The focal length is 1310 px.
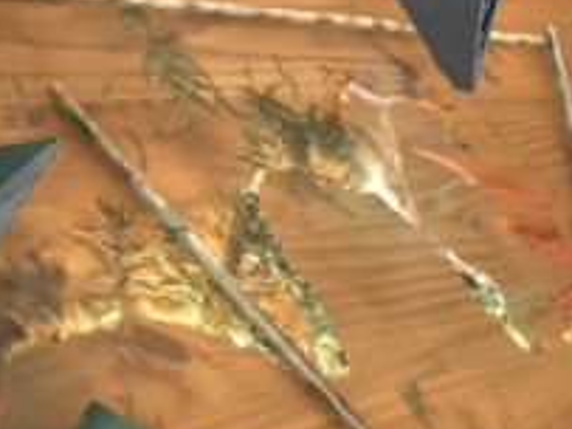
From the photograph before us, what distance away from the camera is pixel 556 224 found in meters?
0.670

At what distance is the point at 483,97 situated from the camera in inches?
27.98

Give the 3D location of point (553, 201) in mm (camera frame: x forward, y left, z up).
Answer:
(684, -136, 7)

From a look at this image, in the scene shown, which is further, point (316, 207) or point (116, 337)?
point (316, 207)

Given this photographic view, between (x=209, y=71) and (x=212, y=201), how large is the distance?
7.9 cm

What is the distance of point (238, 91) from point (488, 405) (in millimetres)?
166

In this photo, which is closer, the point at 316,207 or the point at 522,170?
the point at 316,207

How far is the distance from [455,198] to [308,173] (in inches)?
3.76

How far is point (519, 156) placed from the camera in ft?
2.273

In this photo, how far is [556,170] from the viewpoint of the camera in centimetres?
70.9

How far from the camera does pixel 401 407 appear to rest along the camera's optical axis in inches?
19.55

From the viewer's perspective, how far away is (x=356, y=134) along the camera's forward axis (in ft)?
1.977

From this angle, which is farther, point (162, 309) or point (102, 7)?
point (102, 7)

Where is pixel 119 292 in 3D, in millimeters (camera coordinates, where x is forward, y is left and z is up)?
(438, 56, -26)

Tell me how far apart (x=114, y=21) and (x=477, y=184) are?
20.7 centimetres

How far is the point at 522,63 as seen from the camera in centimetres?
77.3

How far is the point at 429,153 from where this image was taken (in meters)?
0.634
